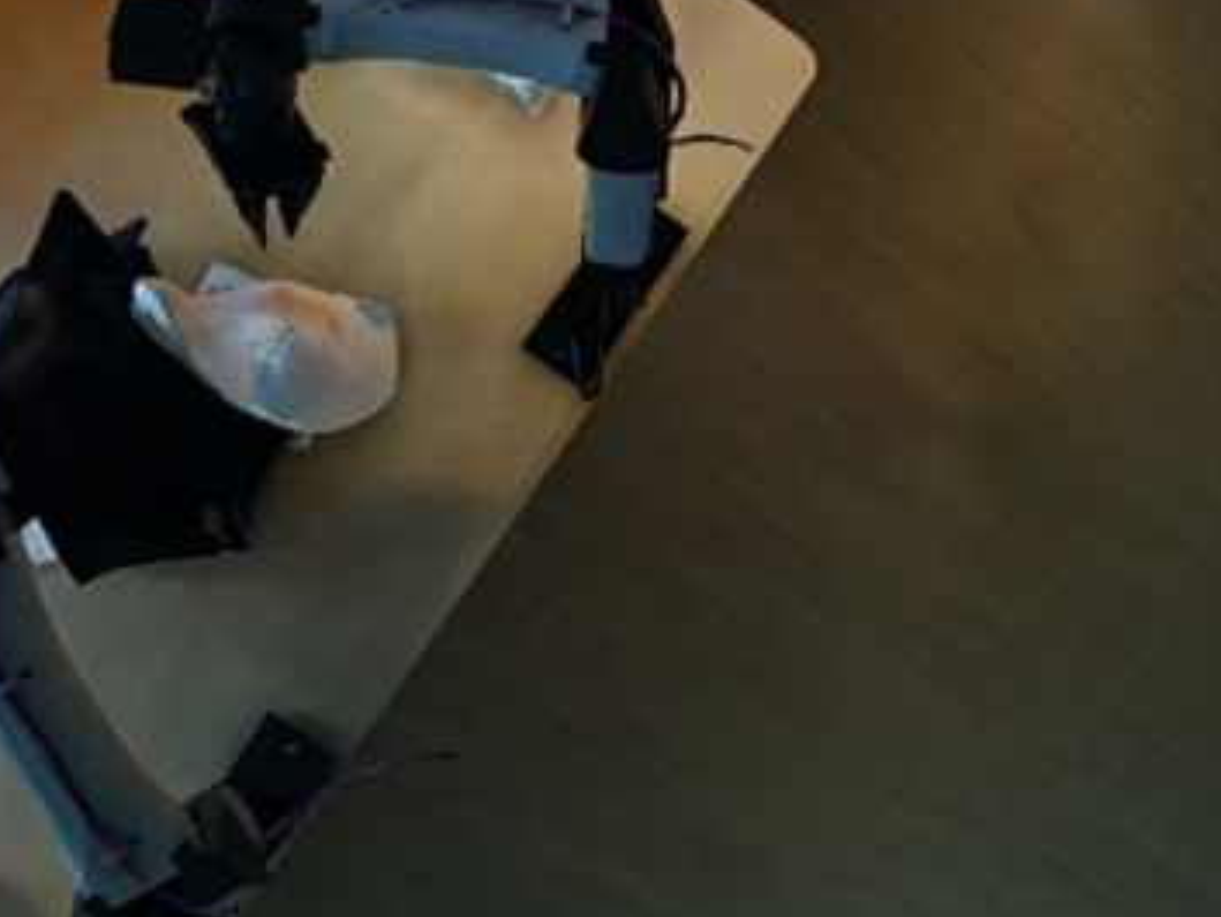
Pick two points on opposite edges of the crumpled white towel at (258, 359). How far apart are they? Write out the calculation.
Actual size: about 12.2 cm
Opposite edges: (245, 414), (279, 280)
Apparent size = sqrt((279 - 245)^2 + (414 - 280)^2) = 138 px
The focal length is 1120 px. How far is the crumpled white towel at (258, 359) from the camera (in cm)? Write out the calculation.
Depth = focal length * actual size / apparent size = 1120 * 12.2 / 138 = 99.0 cm
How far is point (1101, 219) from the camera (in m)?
2.165
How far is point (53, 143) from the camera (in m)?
1.024
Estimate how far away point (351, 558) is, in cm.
101.0
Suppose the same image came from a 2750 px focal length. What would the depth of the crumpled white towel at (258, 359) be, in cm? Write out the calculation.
Depth = focal length * actual size / apparent size = 2750 * 12.2 / 138 = 243.1 cm
